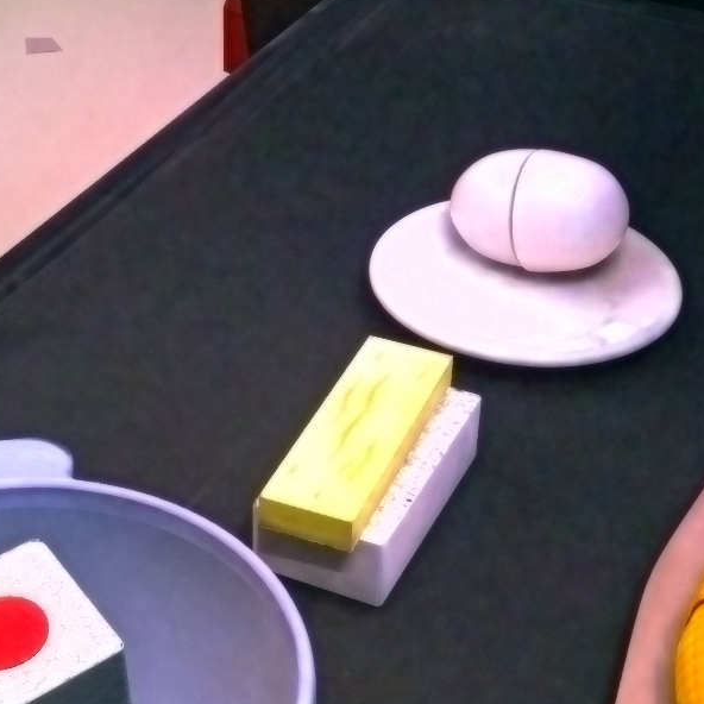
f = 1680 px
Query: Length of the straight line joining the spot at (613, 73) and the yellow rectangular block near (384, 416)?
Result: 304 mm
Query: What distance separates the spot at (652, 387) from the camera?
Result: 511 mm
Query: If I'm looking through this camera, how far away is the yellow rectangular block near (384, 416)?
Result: 440 mm
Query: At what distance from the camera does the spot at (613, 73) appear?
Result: 695 mm
